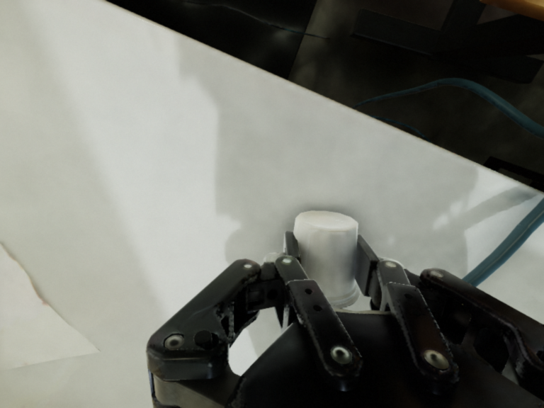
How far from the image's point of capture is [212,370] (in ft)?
0.24

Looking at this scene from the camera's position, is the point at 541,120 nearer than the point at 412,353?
No

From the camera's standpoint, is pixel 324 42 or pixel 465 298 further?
pixel 324 42

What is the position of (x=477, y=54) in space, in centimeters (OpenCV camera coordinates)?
(51.8, -37.8, 64.7)

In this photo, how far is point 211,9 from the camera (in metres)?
0.83

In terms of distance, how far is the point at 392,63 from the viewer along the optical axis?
2.907ft

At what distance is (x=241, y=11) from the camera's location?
2.709 feet

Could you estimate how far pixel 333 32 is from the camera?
2.799 feet

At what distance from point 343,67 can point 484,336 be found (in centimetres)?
96.9

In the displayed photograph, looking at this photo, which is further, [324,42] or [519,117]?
[324,42]

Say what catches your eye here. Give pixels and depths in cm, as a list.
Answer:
- blue cable [490, 263]: 16.3 cm

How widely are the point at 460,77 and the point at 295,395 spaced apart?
1.17 m

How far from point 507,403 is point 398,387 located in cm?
2.7

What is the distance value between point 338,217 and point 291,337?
3.74 inches

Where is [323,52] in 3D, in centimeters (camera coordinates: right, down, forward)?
(17.6, -51.8, 87.9)

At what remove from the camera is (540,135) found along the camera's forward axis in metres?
0.21

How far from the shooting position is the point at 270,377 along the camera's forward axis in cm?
6.8

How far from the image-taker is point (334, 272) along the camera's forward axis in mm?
143
